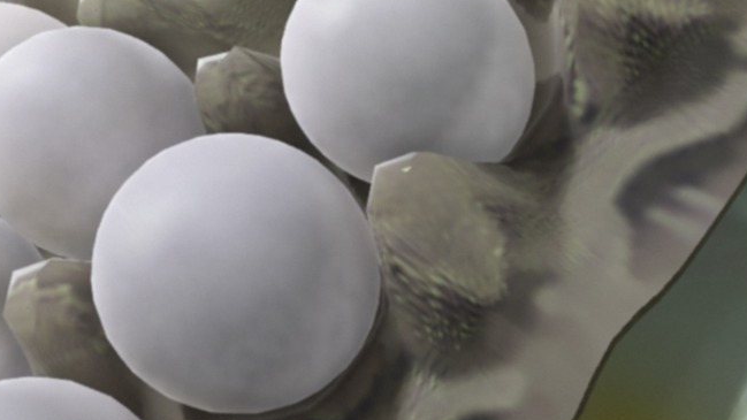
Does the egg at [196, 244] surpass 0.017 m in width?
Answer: yes
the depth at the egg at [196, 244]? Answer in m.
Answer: approx. 0.120 m
